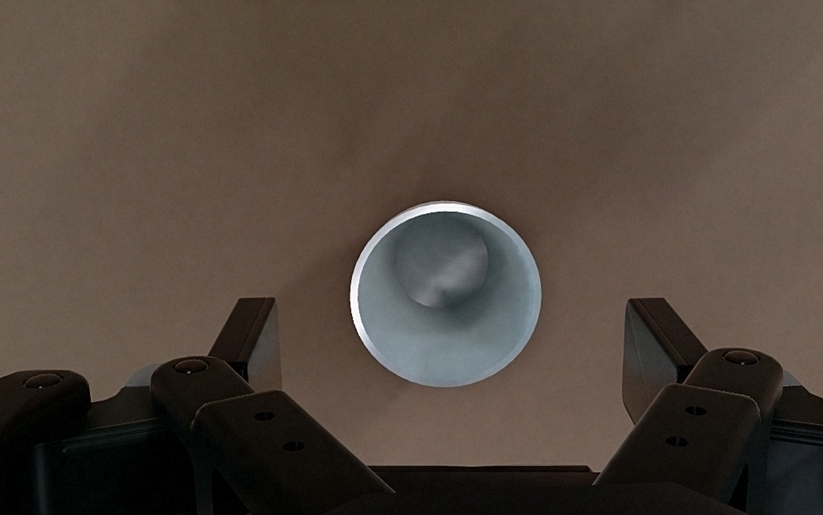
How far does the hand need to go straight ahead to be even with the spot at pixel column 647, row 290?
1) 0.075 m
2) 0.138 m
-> 1
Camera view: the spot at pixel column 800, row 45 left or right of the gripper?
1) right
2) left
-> 1
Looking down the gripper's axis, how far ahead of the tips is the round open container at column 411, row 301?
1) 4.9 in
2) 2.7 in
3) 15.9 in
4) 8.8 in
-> 2
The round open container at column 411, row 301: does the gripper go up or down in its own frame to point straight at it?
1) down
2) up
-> 1
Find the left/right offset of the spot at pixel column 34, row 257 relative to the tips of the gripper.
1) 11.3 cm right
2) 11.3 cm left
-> 2
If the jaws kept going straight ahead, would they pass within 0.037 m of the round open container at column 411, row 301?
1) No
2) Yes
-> 2
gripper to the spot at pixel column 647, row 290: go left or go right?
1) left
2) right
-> 2
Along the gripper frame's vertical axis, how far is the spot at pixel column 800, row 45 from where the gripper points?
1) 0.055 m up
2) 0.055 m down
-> 1
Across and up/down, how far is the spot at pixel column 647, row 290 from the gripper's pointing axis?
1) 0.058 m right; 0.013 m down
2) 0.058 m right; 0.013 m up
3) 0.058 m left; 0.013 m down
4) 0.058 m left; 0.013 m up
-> 1
